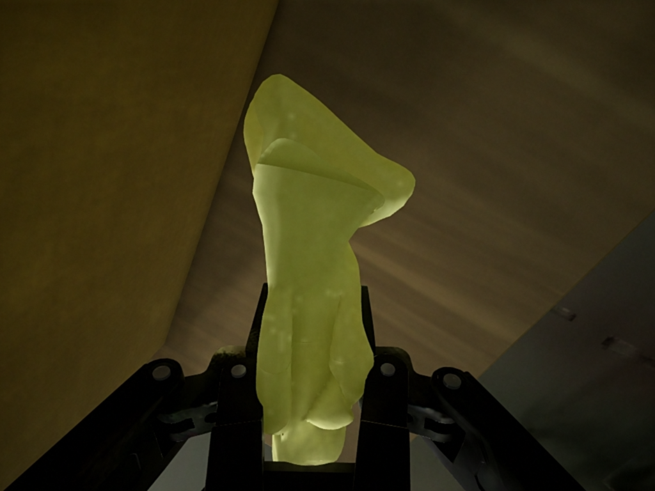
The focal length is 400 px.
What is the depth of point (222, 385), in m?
0.115
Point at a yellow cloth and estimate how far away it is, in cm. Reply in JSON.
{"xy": [361, 187], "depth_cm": 13.6}
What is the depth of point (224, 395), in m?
0.112
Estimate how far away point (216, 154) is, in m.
0.278
